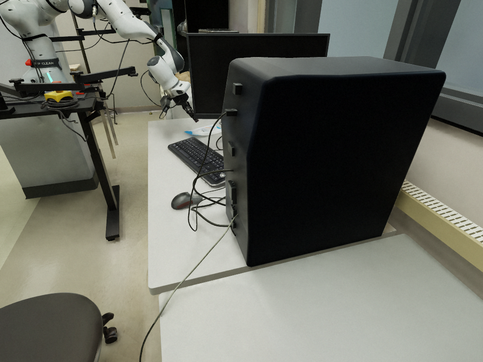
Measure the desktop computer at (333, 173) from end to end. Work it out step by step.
Actual size ~ 50.5 cm
Opposite edges: (332, 57), (334, 247)
Size in pixels = sqrt((334 - 332)**2 + (247 - 57)**2) = 190 px
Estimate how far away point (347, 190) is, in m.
0.66
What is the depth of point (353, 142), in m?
0.59
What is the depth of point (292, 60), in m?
0.65
